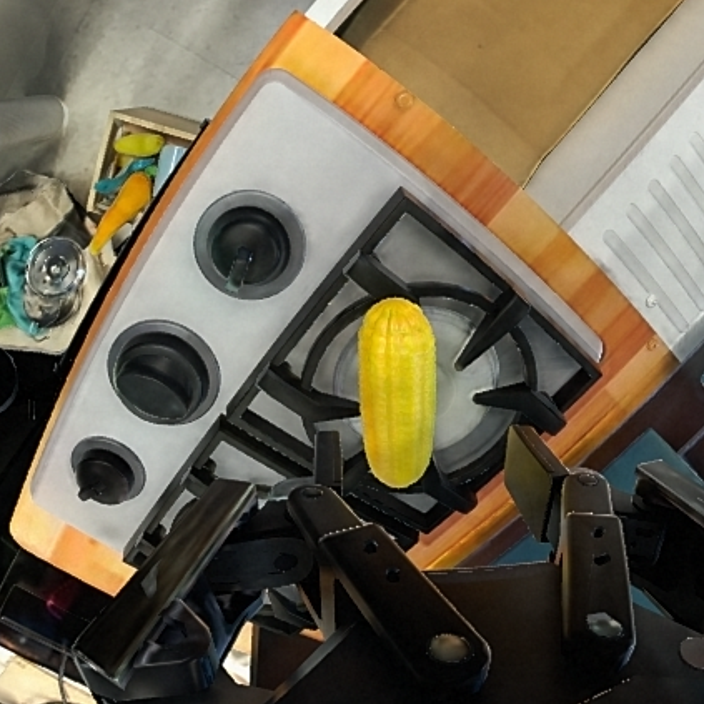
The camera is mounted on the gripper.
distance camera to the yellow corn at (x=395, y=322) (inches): 7.6
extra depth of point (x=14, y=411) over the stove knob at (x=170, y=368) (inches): 22.2
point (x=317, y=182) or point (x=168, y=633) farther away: point (x=317, y=182)
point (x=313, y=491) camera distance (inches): 4.6
